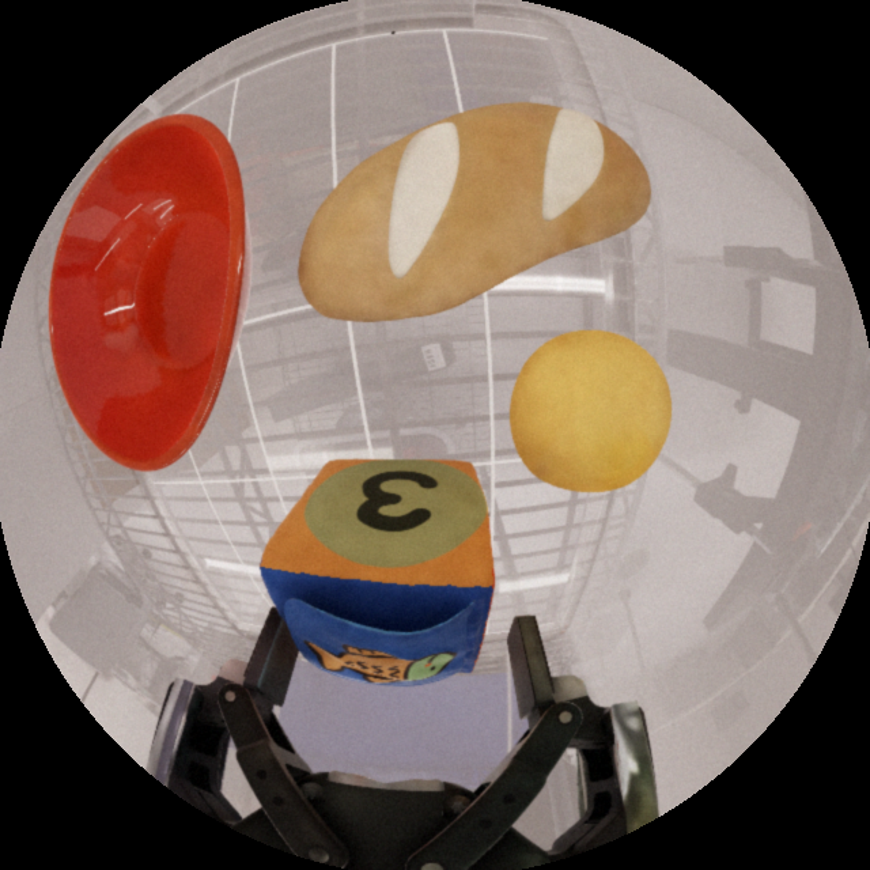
### How much should the hand move in the plane at right angles to the fingers to point right at the red bowl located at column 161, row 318?
(A) left: 141 mm, up: 126 mm
(B) left: 141 mm, down: 126 mm
(C) right: 141 mm, up: 126 mm
(D) right: 141 mm, down: 126 mm
(A) left: 141 mm, up: 126 mm

### Horizontal and vertical move so the jaws point at the brown oval toy located at column 519, row 186?
(A) right: 36 mm, up: 148 mm
(B) left: 36 mm, up: 148 mm
(C) right: 36 mm, down: 148 mm
(D) left: 36 mm, down: 148 mm
(A) right: 36 mm, up: 148 mm

### Calculate the gripper-frame translation, excluding approach, that aligns the gripper with the surface at column 116, row 401.
(A) right: 164 mm, down: 87 mm
(B) right: 164 mm, up: 87 mm
(C) left: 164 mm, up: 87 mm
(D) left: 164 mm, down: 87 mm
(C) left: 164 mm, up: 87 mm

### By how much, and which way, is the surface at column 116, row 352 off to the side of the gripper?
(A) left: 175 mm
(B) right: 175 mm
(A) left: 175 mm

### You're looking through the wrist camera. How would you move to aim straight at the surface at column 196, row 385?
(A) left: 107 mm, up: 86 mm
(B) right: 107 mm, up: 86 mm
(C) left: 107 mm, down: 86 mm
(D) right: 107 mm, down: 86 mm
(A) left: 107 mm, up: 86 mm

### How far ahead of the fingertips is the red bowl, measured along the gripper's pointing direction?
(A) 30 mm
(B) 54 mm
(C) 97 mm
(B) 54 mm

